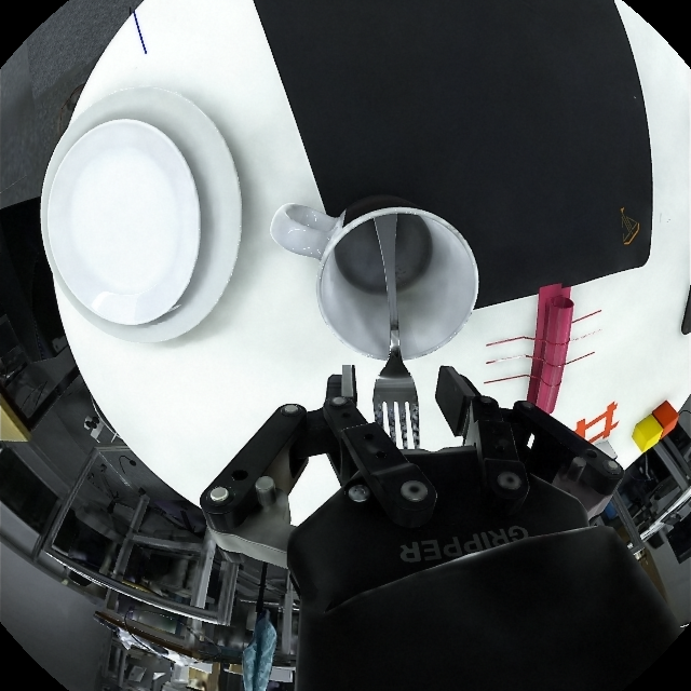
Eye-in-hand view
**Does the TCP fall short of the spot at (157, 351) after 9 cm along its heading?**
yes

**Say whether the arm needs to shift left or right to align with the dark pink roll seen at (551, 300).**
right

**In gripper terms, how much left/right and up/down until the tool tip points at the silver fork seen at (385, 384)?**
left 0.5 cm, then down 0.6 cm

